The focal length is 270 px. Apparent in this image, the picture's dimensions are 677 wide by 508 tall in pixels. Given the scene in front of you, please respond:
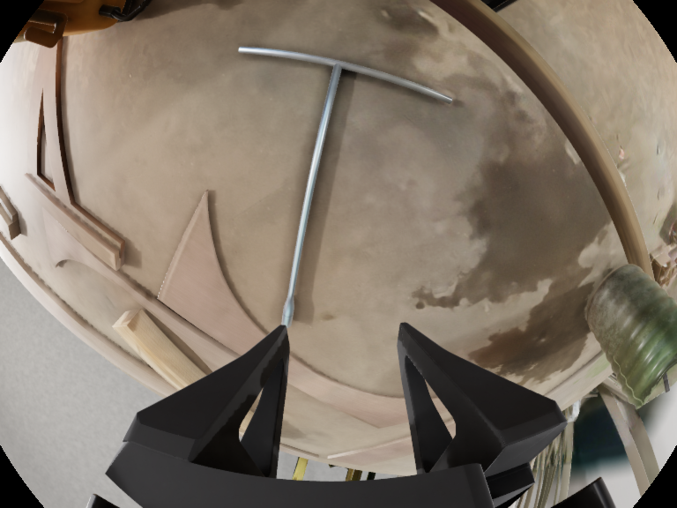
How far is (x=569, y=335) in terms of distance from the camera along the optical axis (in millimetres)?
332

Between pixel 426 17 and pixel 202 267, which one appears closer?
pixel 426 17

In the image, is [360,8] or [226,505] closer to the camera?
[226,505]

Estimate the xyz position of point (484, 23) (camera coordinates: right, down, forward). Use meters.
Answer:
(0.152, -0.240, 0.175)

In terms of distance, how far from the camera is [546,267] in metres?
0.270

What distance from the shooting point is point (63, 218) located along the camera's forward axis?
26.5 centimetres

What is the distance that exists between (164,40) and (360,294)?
1.195ft

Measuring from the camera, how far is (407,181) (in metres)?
0.238

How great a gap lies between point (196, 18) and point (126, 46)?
0.333ft

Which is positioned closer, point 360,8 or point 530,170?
point 360,8

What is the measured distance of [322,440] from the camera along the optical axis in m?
0.577

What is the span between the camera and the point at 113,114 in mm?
209

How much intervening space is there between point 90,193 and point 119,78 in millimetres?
177

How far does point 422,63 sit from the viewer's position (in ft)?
0.594

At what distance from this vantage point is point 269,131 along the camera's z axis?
0.733 feet

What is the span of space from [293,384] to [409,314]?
0.242m

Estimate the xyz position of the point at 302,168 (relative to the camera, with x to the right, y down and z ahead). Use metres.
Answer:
(-0.033, -0.079, 0.240)
